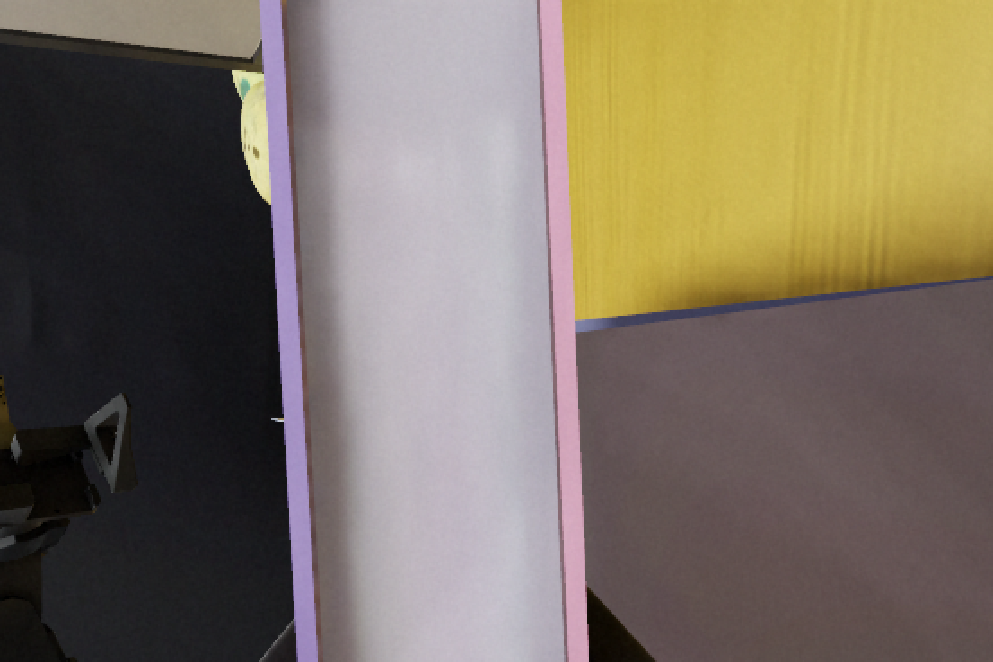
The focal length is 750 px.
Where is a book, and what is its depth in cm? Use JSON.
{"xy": [476, 305], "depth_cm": 7.6}
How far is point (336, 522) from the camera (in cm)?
7.7
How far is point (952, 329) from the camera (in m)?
0.172
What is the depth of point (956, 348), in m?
0.171
